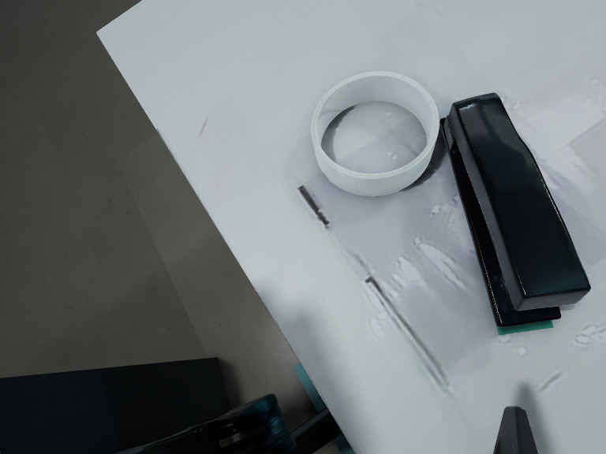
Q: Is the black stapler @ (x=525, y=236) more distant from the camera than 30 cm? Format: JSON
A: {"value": false}
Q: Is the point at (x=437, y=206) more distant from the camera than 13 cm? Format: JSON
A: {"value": true}
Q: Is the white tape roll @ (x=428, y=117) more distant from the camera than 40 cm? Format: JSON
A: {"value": false}
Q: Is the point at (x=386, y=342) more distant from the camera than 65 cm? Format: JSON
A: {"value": false}
